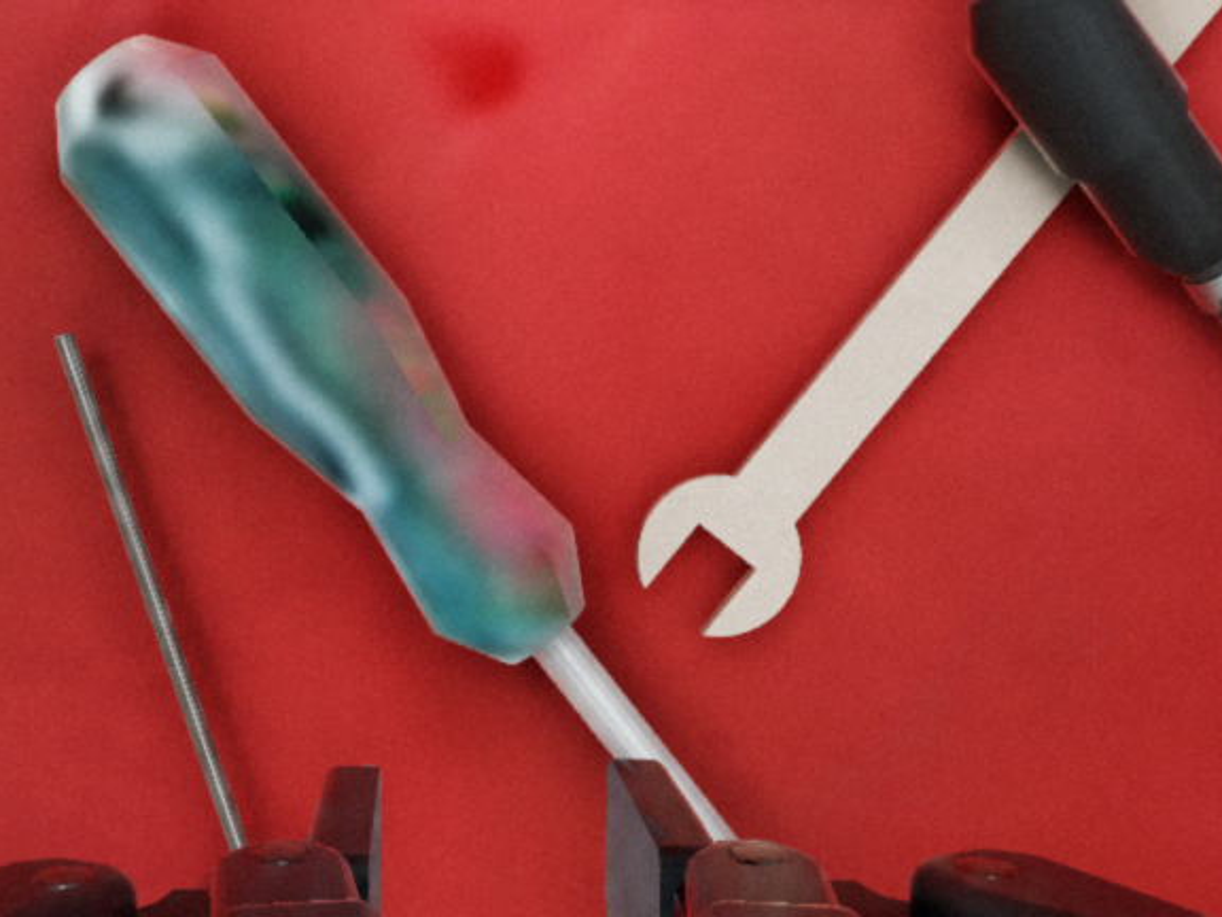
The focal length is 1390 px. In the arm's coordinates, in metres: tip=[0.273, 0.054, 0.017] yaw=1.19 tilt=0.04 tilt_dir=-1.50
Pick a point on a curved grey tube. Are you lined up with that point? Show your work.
Curved grey tube: pixel (1189, 219)
Spot straight below the gripper: (490, 751)
Offset right in the picture ≈ 0.093 m
Offset up in the picture ≈ 0.079 m
Picture right, in the arm's axes = (cos(yaw), sin(yaw)) = (cos(1.19), sin(1.19)) = (0.372, 0.928)
Picture up, in the arm's axes = (-sin(yaw), cos(yaw)) = (-0.928, 0.372)
Move = offset right · picture right + offset up · picture up = 0.093 · (0.372, 0.928) + 0.079 · (-0.928, 0.372) = (-0.039, 0.116) m
New position = tip + move = (0.273, 0.054) + (-0.039, 0.116) = (0.234, 0.170) m
Length of the move = √((-0.039)² + 0.116²) = 0.122 m
Lined up (within 0.02 m)? 0.122 ≥ 0.02, so no
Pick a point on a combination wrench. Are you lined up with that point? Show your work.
Combination wrench: pixel (749, 527)
Spot straight below the gripper: (490, 751)
Offset right in the picture ≈ 0.038 m
Offset up in the picture ≈ 0.035 m
Picture right, in the arm's axes = (cos(yaw), sin(yaw)) = (cos(1.19), sin(1.19)) = (0.372, 0.928)
Picture up, in the arm's axes = (-sin(yaw), cos(yaw)) = (-0.928, 0.372)
Move = offset right · picture right + offset up · picture up = 0.038 · (0.372, 0.928) + 0.035 · (-0.928, 0.372) = (-0.018, 0.048) m
New position = tip + move = (0.273, 0.054) + (-0.018, 0.048) = (0.255, 0.102) m
Length of the move = √((-0.018)² + 0.048²) = 0.051 m
Lined up (within 0.02 m)? 0.051 ≥ 0.02, so no
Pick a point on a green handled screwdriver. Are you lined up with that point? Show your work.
Green handled screwdriver: pixel (287, 330)
Spot straight below the gripper: (490, 751)
Offset right in the picture ≈ -0.028 m
Offset up in the picture ≈ 0.063 m
Picture right, in the arm's axes = (cos(yaw), sin(yaw)) = (cos(1.19), sin(1.19)) = (0.372, 0.928)
Picture up, in the arm's axes = (-sin(yaw), cos(yaw)) = (-0.928, 0.372)
Move = offset right · picture right + offset up · picture up = -0.028 · (0.372, 0.928) + 0.063 · (-0.928, 0.372) = (-0.069, -0.003) m
New position = tip + move = (0.273, 0.054) + (-0.069, -0.003) = (0.204, 0.051) m
Length of the move = √((-0.069)² + (-0.003)²) = 0.069 m
Lined up (within 0.02 m)? 0.069 ≥ 0.02, so no
